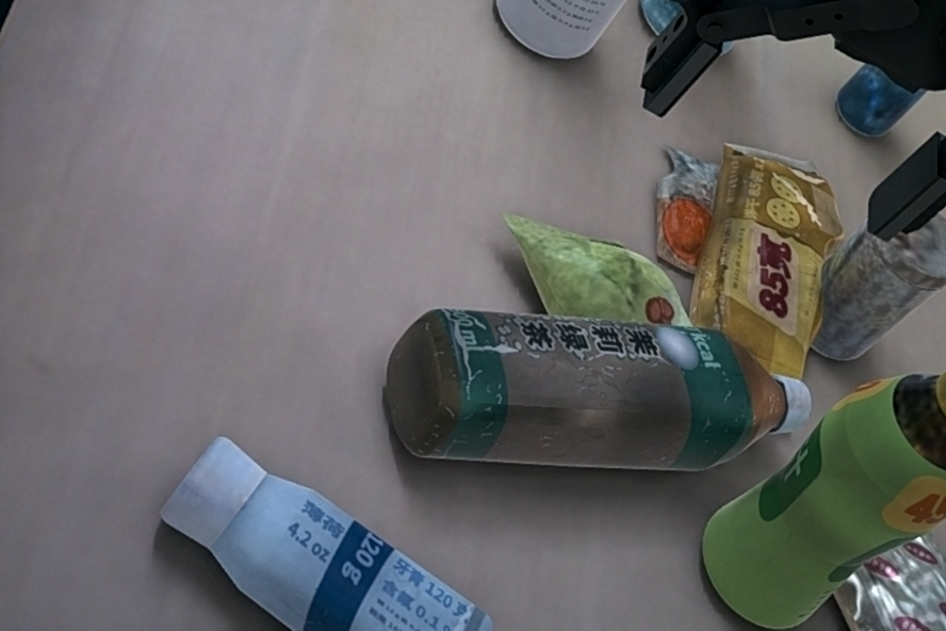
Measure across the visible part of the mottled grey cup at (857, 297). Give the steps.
Actual size ≈ 5.2 cm
Edge pixels: (822, 264), (890, 329)
Size in the image = sqrt((890 - 822)^2 + (329 - 264)^2) = 94 px
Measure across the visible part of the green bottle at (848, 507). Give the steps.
Actual size ≈ 6.0 cm
Edge pixels: (799, 448), (886, 552)
Size in the image = sqrt((886 - 799)^2 + (552 - 448)^2) = 136 px
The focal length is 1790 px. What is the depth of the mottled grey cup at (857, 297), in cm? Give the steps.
Depth = focal length * actual size / size in the image = 1790 * 5.2 / 94 = 99.0 cm
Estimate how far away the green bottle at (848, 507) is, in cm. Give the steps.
Depth = focal length * actual size / size in the image = 1790 * 6.0 / 136 = 79.0 cm
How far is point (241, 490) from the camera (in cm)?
72.8
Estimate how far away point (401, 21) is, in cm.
100.7
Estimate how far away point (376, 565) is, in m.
0.74
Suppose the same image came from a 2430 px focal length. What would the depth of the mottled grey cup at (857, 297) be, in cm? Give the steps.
Depth = focal length * actual size / size in the image = 2430 * 5.2 / 94 = 134.4 cm
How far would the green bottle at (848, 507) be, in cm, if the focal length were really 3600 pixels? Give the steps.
Depth = focal length * actual size / size in the image = 3600 * 6.0 / 136 = 158.8 cm
